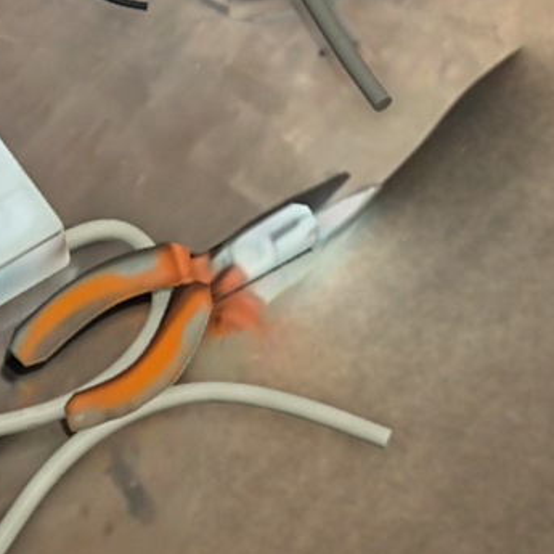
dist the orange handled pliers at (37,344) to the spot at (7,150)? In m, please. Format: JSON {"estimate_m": 0.09}
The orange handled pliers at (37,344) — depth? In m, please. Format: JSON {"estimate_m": 1.30}
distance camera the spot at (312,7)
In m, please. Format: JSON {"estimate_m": 1.38}
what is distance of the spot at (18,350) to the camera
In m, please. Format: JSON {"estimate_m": 1.30}
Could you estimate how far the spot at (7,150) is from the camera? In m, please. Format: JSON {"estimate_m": 1.33}
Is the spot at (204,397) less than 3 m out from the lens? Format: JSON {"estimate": true}
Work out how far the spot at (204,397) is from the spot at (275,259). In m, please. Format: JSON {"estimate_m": 0.07}
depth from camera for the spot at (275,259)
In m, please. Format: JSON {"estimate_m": 1.32}
